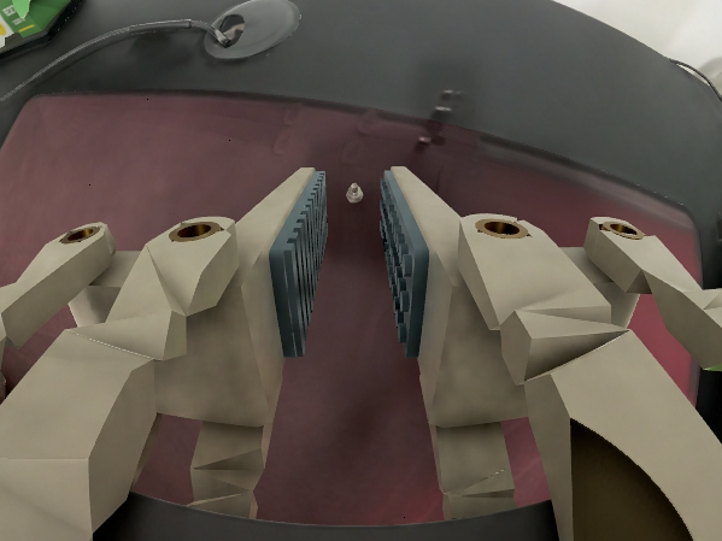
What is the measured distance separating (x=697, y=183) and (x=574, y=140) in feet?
0.335

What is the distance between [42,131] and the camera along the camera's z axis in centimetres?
13.7

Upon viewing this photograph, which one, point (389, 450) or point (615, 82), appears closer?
point (389, 450)

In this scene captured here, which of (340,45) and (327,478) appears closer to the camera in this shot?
(327,478)

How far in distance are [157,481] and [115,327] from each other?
13.0cm

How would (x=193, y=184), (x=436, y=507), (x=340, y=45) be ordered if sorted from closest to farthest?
1. (x=436, y=507)
2. (x=193, y=184)
3. (x=340, y=45)

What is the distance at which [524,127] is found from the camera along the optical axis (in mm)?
138

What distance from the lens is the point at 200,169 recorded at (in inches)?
5.08

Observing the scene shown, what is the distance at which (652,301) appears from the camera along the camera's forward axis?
0.384ft

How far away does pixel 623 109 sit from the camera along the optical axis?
0.471ft

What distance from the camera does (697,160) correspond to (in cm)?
13.8

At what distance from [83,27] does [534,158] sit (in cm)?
33.6

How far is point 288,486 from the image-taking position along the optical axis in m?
0.104

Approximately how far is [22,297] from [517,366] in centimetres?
4.2

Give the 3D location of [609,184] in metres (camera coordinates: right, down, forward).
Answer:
(0.116, -0.038, 0.129)

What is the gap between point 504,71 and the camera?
0.146 metres

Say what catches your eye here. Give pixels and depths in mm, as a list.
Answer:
- cable grommet [275,16]: 151 mm
- green white carton [39,12]: 143 mm
- dark cable [131,30]: 139 mm

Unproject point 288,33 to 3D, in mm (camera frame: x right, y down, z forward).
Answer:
(-38, -124, 149)
